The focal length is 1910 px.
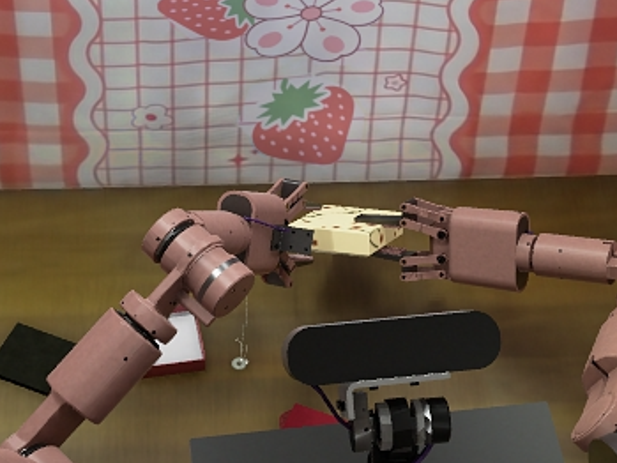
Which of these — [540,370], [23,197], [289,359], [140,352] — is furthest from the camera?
[23,197]

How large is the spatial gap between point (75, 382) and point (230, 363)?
0.453m

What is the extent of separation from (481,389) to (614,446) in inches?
25.95

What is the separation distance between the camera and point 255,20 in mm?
2179

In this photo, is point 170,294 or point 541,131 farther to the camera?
point 541,131

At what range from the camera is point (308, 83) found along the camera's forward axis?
227.3 centimetres

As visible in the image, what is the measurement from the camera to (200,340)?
2.213 m

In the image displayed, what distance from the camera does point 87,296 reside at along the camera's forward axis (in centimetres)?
228.0

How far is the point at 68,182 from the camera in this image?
2.389m

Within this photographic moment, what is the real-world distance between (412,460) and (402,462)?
1.0 cm

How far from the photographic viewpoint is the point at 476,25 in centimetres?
220.1

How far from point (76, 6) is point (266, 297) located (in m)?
0.420

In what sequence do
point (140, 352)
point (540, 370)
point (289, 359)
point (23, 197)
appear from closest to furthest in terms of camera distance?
point (289, 359)
point (140, 352)
point (540, 370)
point (23, 197)

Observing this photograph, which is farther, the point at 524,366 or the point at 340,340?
the point at 524,366

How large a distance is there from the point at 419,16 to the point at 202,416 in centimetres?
52.0

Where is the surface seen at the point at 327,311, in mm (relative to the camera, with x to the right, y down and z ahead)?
(23, 96, 2274)

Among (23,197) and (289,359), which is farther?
(23,197)

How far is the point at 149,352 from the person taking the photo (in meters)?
1.796

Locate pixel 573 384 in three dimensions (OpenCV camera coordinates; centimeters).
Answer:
(30.7, 17.7, 221.3)

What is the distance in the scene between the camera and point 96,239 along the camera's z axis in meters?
2.339

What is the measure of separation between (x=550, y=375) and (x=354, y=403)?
0.889 m

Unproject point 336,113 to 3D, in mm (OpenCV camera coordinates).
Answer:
(34, -142, 2318)

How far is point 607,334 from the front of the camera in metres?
1.961
